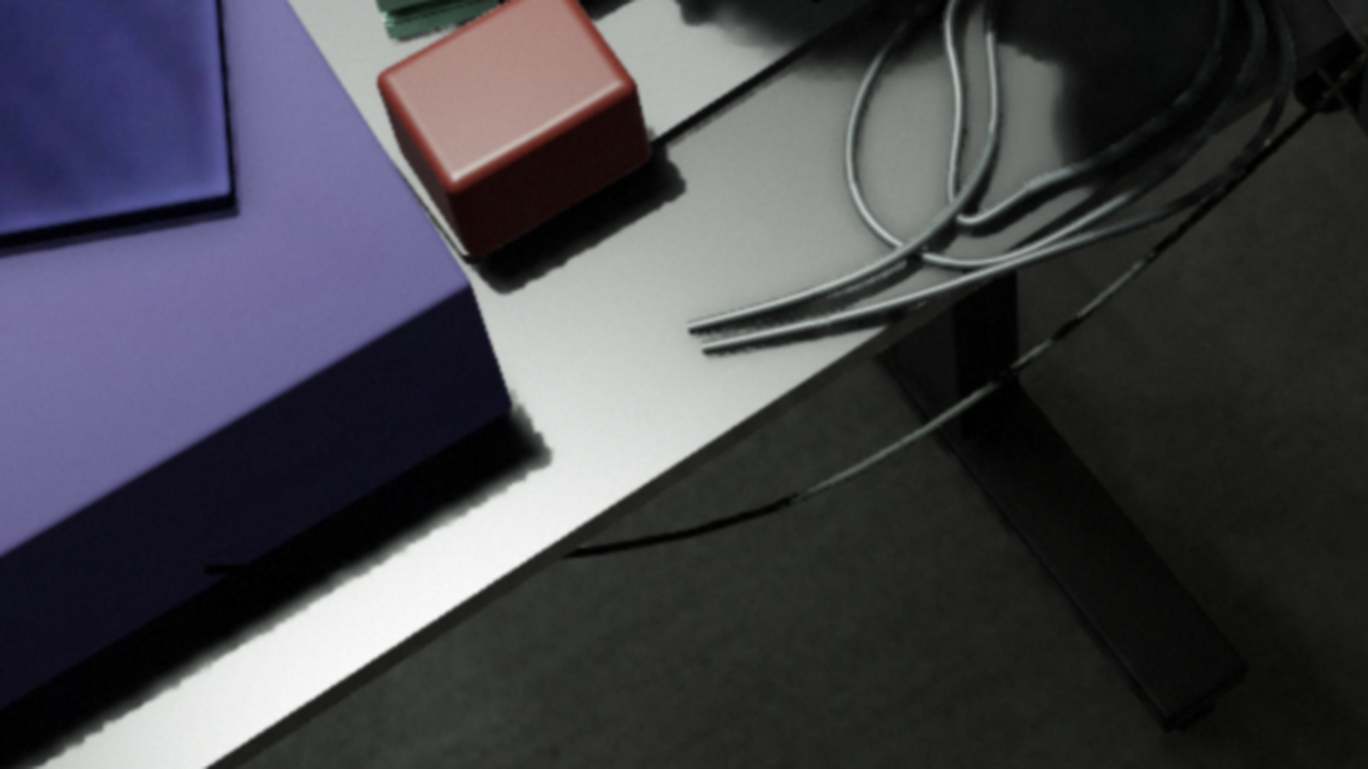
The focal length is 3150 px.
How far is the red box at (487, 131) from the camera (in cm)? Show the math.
Physical span ≈ 10.3 cm
Edges: (416, 172), (617, 57)
Span in pixels = √((617 - 416)² + (172 - 57)²) = 232 px
Depth = focal length × physical span / span in pixels = 3150 × 10.3 / 232 = 139.8 cm
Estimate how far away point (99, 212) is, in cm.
128.1
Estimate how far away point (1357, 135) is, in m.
2.45
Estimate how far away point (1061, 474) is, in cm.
225.3
